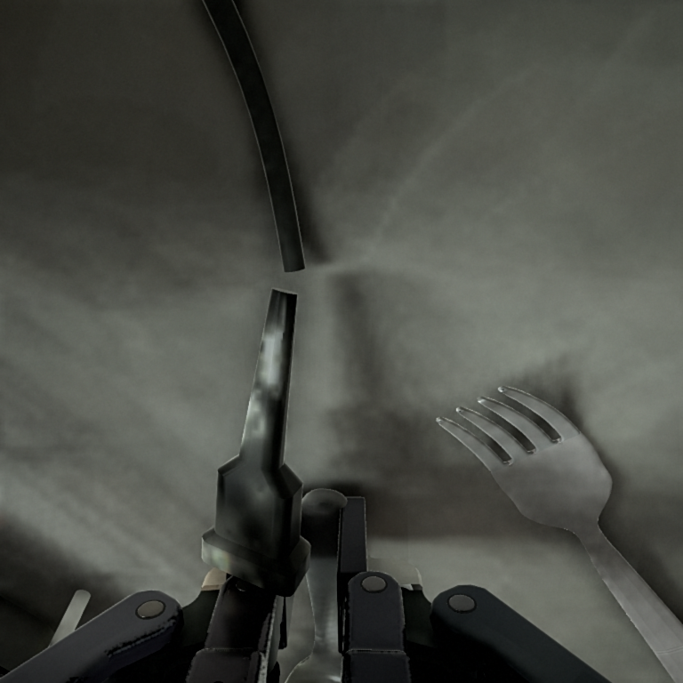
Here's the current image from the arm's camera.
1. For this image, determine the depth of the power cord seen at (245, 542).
4.6 inches
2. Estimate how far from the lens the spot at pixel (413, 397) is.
5.7 inches
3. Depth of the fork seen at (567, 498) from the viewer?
6.1 inches
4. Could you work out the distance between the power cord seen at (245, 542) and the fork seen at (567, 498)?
3.6 inches
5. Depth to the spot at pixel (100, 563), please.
7.4 inches
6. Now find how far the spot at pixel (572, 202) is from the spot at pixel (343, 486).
3.8 inches
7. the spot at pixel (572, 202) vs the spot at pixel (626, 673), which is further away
the spot at pixel (626, 673)
